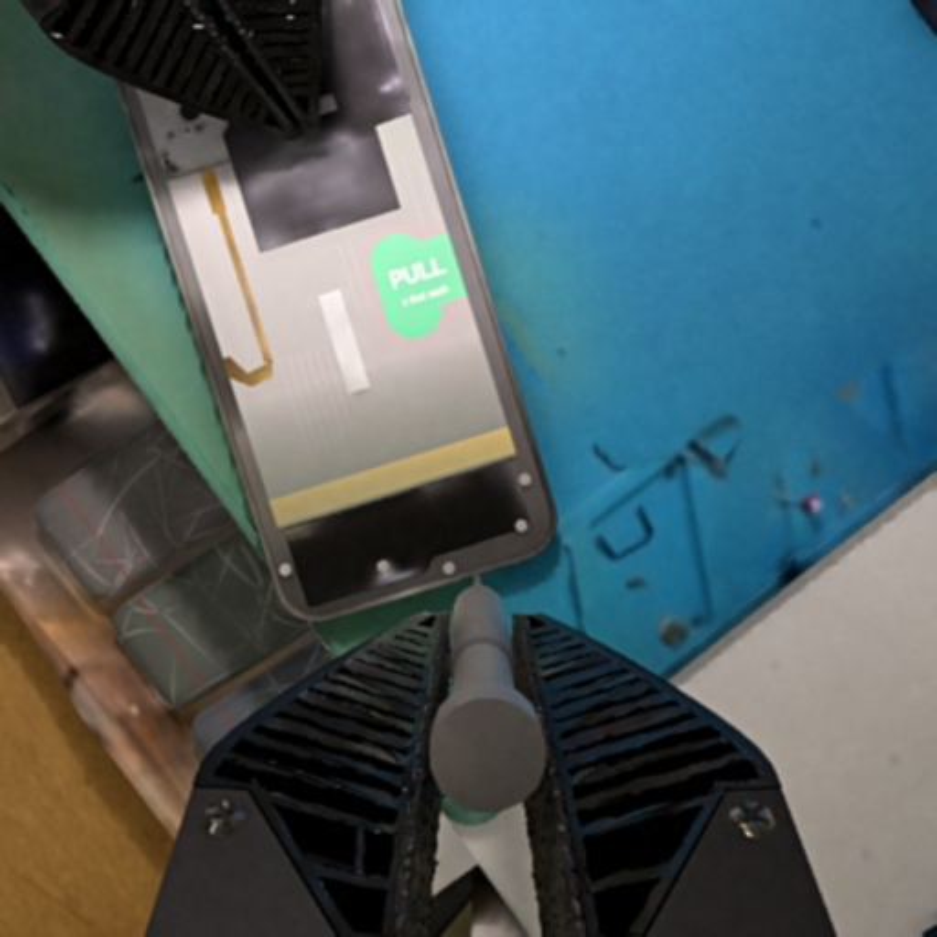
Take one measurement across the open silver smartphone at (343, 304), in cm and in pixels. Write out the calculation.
Physical span ≈ 7.0 cm
Edge pixels: (199, 349), (480, 263)
Apparent span = √((480 − 199)² + (349 − 263)²) = 294 px
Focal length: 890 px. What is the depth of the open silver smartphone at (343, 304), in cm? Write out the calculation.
Depth = focal length × physical span ÷ apparent span = 890 × 7.0 ÷ 294 = 21.2 cm
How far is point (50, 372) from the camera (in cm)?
29.9
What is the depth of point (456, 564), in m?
0.214
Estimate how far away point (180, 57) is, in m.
0.186
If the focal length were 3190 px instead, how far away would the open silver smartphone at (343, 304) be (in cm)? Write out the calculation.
Depth = focal length × physical span ÷ apparent span = 3190 × 7.0 ÷ 294 = 76.0 cm
